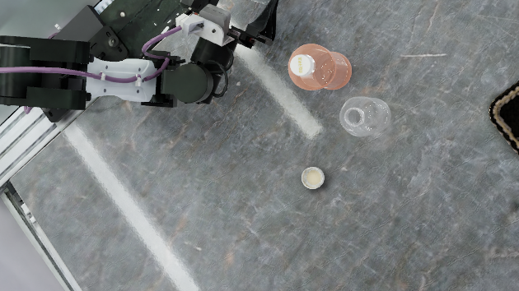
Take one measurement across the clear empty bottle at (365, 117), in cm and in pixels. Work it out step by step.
Real size ≈ 5.6 cm
Opposite edges: (363, 96), (367, 135)
Size in pixels = sqrt((367 - 363)^2 + (135 - 96)^2) = 39 px
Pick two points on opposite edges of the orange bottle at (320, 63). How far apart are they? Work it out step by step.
Real size ≈ 6.3 cm
Opposite edges: (320, 45), (320, 89)
Size in pixels = 89 - 45 = 44 px
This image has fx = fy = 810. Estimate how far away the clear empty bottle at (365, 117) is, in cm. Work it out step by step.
Distance from the camera = focal length * real size / size in pixels = 810 * 5.6 / 39 = 116.3 cm
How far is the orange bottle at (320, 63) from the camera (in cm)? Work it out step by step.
Distance from the camera = focal length * real size / size in pixels = 810 * 6.3 / 44 = 116.0 cm
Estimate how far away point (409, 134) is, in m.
1.266
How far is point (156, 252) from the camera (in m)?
1.411
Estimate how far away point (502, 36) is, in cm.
122.4
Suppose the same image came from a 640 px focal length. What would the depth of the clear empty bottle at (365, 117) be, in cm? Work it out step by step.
Distance from the camera = focal length * real size / size in pixels = 640 * 5.6 / 39 = 91.9 cm
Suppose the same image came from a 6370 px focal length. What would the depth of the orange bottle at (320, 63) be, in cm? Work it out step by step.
Distance from the camera = focal length * real size / size in pixels = 6370 * 6.3 / 44 = 912.1 cm
